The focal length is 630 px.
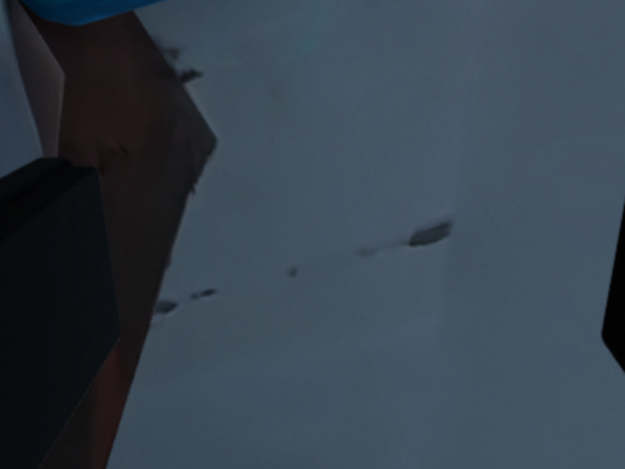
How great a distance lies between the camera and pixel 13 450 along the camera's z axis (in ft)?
0.183

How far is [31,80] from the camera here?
191 millimetres

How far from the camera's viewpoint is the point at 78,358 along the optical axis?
2.71 inches

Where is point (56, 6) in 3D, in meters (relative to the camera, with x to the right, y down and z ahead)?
(-0.081, -0.072, 0.204)

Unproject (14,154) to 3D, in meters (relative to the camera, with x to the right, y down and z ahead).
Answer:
(-0.078, -0.021, 0.171)

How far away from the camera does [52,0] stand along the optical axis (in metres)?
0.202

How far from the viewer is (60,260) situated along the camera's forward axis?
0.210 feet

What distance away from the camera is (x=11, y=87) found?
0.575 ft

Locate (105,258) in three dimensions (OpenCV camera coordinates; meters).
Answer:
(-0.024, 0.003, 0.076)

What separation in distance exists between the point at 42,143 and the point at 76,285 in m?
0.138

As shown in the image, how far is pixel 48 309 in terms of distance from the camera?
62mm

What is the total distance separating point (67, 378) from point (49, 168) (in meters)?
0.022

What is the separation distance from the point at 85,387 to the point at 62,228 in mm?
18

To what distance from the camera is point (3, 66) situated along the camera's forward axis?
174mm

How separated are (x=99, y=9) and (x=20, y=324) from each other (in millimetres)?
178

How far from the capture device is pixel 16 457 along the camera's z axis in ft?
0.185

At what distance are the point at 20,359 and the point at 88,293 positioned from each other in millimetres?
15
